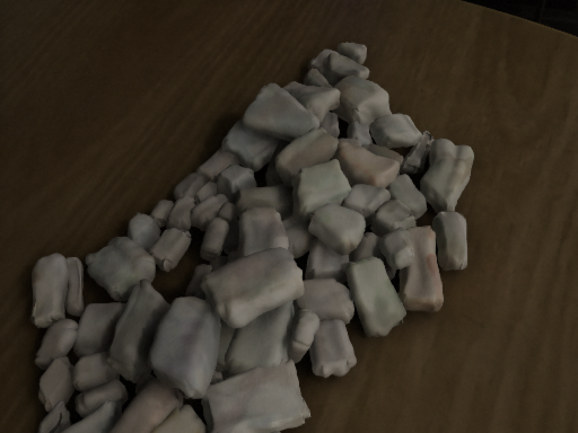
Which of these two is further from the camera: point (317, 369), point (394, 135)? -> point (394, 135)
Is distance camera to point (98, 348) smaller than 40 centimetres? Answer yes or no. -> yes
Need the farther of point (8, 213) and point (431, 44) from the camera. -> point (431, 44)
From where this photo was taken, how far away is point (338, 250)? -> 21.8 centimetres
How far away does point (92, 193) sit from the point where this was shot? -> 26.1 centimetres
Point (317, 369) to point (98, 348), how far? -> 7.7 centimetres
